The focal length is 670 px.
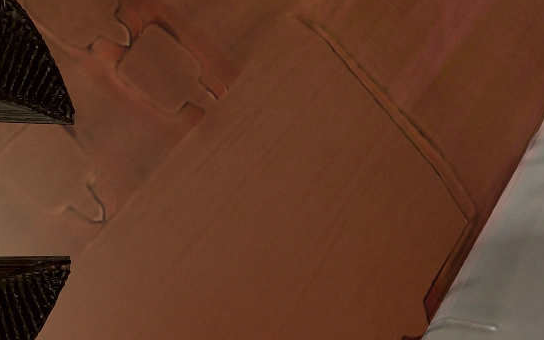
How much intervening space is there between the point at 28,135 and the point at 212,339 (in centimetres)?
14.6

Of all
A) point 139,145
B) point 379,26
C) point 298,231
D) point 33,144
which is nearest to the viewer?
point 33,144

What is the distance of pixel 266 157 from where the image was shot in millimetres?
391

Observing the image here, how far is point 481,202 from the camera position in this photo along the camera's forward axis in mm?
517

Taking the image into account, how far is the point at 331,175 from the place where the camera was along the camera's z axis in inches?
16.61

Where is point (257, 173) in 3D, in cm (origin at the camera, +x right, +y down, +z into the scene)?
(-0.8, 0.2, 38.7)

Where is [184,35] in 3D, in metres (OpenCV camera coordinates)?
(-0.047, -0.072, 0.359)

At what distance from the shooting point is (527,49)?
0.559 metres

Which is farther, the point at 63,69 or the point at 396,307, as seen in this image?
the point at 396,307

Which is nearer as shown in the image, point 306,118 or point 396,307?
point 306,118

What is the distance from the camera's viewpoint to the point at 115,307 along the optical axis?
0.333 m

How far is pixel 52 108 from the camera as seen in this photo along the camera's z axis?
17.9cm

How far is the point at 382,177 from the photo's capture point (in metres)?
0.450

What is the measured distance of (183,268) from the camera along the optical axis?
35.6 centimetres

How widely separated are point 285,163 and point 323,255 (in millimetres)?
64

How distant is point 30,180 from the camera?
0.308 meters

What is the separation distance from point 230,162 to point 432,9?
0.686 feet

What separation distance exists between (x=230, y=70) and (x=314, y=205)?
9.9 cm

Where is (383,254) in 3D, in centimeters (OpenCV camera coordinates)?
(7.4, 5.6, 44.9)

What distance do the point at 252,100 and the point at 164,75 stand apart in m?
0.057

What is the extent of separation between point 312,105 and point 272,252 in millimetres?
93

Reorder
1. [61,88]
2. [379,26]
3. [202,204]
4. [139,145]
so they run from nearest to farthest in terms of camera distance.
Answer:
[61,88], [139,145], [202,204], [379,26]
